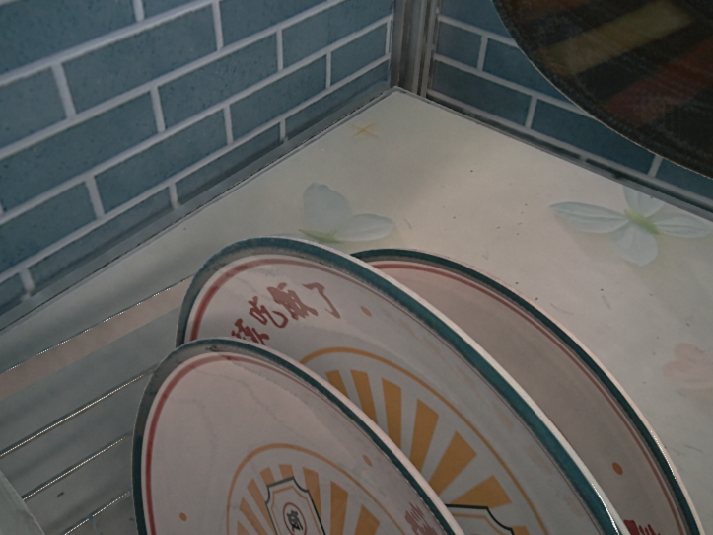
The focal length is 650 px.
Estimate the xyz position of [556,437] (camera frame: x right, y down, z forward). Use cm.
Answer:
(3.6, 3.1, 11.7)

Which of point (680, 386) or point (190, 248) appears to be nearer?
point (680, 386)

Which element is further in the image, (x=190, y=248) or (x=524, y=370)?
(x=190, y=248)

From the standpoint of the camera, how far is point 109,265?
44.1 cm

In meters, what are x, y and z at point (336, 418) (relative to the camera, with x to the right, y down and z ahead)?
(-0.005, 0.037, 0.159)

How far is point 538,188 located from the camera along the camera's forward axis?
0.52 metres

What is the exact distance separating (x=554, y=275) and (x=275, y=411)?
0.31m

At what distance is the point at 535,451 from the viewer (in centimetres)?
13.2

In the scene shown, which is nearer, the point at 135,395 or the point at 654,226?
the point at 135,395

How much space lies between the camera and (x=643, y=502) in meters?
0.17

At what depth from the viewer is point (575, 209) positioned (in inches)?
19.82

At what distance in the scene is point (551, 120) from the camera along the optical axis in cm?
62.9

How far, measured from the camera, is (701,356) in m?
0.40

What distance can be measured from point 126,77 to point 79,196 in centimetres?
8.6

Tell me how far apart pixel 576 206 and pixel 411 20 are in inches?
10.06

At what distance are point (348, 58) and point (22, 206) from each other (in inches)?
12.92

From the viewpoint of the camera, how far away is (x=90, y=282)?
0.43 meters
